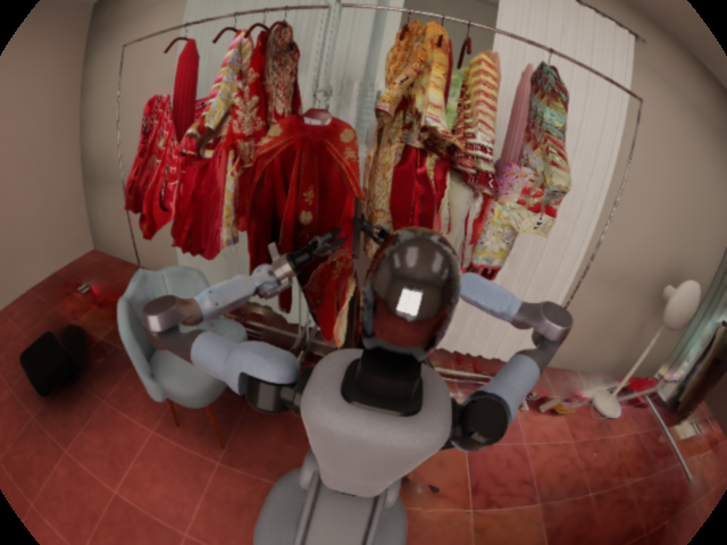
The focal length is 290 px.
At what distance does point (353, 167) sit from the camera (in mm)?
1078

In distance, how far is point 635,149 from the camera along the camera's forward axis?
3.890 feet

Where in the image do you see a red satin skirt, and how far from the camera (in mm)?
(403, 207), 1116 mm

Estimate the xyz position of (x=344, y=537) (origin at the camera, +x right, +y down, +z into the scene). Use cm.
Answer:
(-4.9, 70.0, 54.4)

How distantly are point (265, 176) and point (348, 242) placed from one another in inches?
17.96

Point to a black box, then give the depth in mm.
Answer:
(61, 363), 1046 mm

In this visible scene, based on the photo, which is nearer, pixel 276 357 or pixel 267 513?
pixel 276 357

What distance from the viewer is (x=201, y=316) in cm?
67.7

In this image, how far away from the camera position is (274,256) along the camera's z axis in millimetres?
873

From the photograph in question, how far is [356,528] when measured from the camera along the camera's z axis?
56.1 cm

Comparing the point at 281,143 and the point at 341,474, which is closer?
the point at 341,474

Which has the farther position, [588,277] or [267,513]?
[588,277]

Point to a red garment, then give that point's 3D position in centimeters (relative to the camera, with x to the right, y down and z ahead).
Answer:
(163,184), at (-99.5, -43.7, 116.5)

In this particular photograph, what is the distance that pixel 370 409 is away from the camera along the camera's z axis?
0.415m

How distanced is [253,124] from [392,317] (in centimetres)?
110.1

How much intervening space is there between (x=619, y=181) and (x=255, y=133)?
213.5 centimetres

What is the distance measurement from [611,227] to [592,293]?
1.689 ft

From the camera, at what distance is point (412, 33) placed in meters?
0.896

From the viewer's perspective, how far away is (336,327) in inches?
36.59

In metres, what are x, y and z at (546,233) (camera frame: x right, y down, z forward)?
(0.722, -0.154, 0.985)
